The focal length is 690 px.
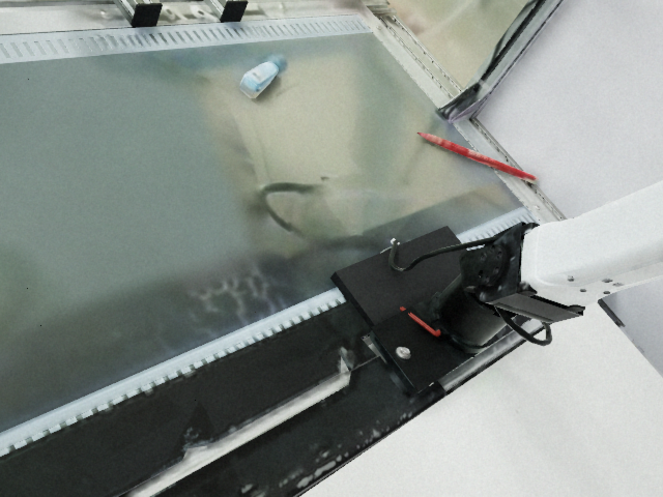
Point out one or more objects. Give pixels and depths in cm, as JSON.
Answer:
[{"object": "red pen", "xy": [463, 152], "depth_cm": 88.6}]

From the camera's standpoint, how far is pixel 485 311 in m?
0.619

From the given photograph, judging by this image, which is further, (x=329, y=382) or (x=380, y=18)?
(x=380, y=18)

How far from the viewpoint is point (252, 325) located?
1.929ft

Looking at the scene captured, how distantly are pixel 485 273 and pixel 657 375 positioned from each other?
0.350m

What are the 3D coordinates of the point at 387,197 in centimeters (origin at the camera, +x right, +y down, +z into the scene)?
(6.3, -5.8, 77.5)

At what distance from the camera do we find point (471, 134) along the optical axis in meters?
0.937

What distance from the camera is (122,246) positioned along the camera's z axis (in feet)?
1.901

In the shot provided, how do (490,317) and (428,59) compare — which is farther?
(428,59)

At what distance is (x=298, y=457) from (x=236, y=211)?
0.244 meters

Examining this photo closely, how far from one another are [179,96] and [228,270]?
8.75 inches

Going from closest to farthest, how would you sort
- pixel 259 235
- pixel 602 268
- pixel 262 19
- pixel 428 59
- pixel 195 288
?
pixel 602 268, pixel 195 288, pixel 259 235, pixel 262 19, pixel 428 59

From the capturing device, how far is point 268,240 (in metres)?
0.656

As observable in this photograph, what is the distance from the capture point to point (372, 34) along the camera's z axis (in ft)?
3.232

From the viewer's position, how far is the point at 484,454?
61.8 centimetres

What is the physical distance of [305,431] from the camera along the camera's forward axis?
1.801 ft

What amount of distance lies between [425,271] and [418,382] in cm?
14.0

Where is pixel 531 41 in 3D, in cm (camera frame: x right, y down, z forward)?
(25.4, -26.2, 87.2)
